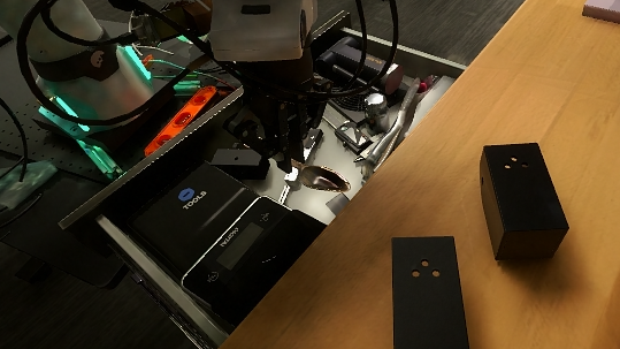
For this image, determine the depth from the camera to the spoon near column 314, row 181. 44.8 cm
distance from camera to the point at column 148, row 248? 53.6 cm
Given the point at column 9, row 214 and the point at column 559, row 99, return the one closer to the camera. The point at column 559, row 99
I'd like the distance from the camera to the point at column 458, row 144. 36.6 cm
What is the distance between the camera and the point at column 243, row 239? 48.5 cm
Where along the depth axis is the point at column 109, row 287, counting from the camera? 61.6 cm
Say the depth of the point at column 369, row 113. 57.5 cm
